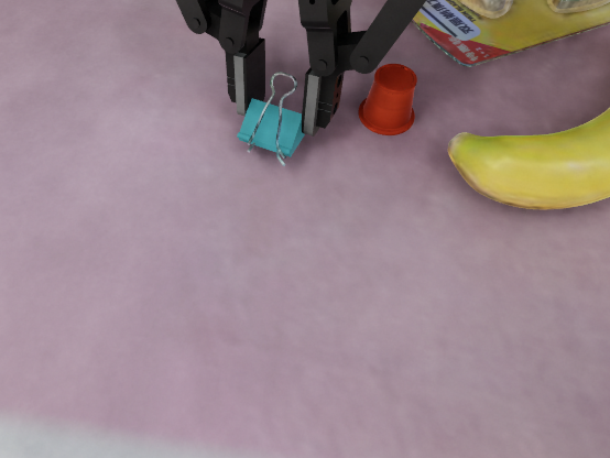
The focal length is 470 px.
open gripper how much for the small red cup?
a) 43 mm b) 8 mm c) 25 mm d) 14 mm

c

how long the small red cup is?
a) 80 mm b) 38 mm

b

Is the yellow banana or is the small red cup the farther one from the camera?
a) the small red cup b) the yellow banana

a

